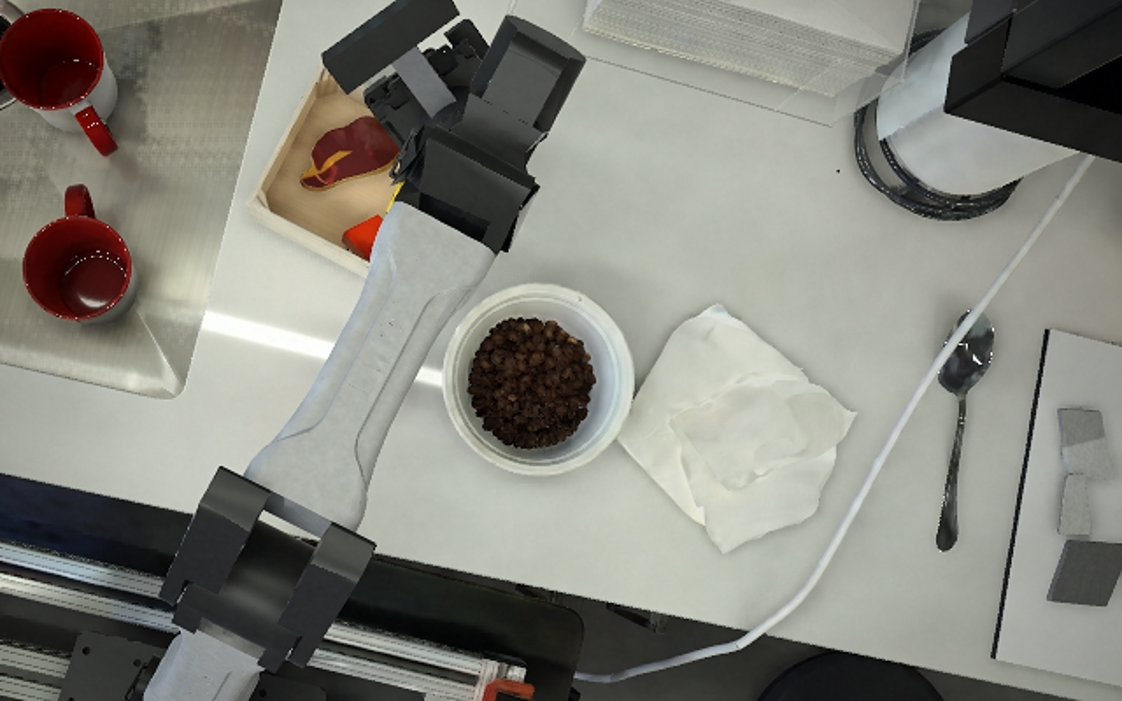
Give me the depth of the white bowl located at (579, 323). Answer: 1157 mm
Measured side to side, is the white bowl located at (579, 323) larger than 70 mm? (yes/no) Answer: Yes
What does the crumpled white napkin located at (698, 430) measure across? Answer: 188 mm
